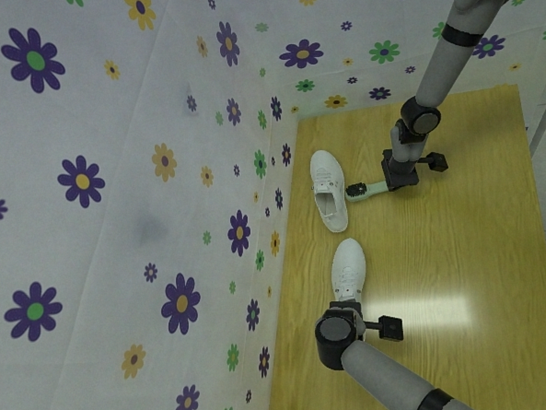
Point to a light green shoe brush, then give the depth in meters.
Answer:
(357, 190), 0.928 meters

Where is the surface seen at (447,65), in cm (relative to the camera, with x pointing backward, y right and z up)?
(-61.3, 30.7, 24.4)

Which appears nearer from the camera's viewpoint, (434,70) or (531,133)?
(434,70)

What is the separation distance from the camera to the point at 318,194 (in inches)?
38.06

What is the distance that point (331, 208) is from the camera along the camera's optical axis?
3.167ft

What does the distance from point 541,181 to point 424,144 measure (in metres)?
1.053

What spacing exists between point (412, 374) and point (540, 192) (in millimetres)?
1394

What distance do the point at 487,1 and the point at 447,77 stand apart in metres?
0.125

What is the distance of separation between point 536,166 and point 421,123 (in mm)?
1162

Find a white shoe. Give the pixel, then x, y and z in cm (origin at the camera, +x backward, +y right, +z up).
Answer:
[343,272], at (-83.2, 17.2, -16.2)

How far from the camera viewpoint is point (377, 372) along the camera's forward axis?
0.465 metres

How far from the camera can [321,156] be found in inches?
39.85

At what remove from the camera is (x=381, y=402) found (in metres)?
0.457

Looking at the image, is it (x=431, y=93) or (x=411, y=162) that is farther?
(x=411, y=162)

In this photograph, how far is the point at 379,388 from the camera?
17.92 inches

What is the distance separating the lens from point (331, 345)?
512 mm

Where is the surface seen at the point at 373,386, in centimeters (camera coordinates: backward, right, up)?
(-46.3, 13.6, -24.3)

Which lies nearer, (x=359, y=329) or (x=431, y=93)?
(x=359, y=329)

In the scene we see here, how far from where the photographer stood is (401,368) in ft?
1.522
